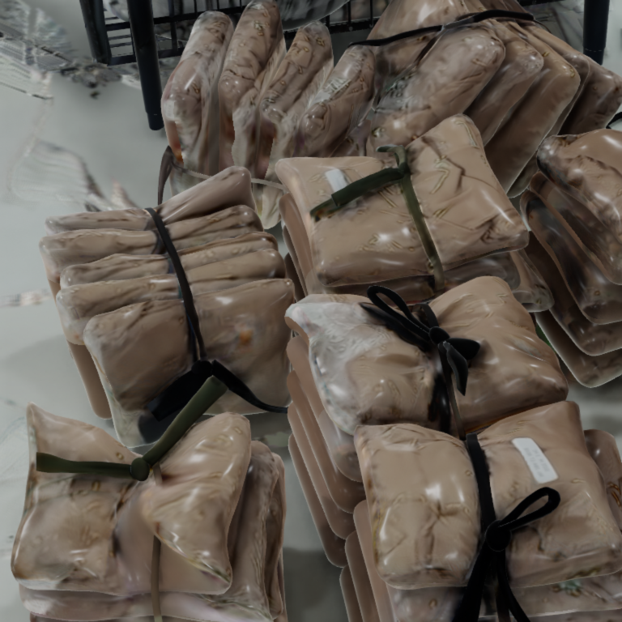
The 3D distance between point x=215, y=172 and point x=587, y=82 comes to 0.3 metres.
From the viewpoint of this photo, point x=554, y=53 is 1.5 metres away.
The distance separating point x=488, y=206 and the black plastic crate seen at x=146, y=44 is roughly 0.4 metres.
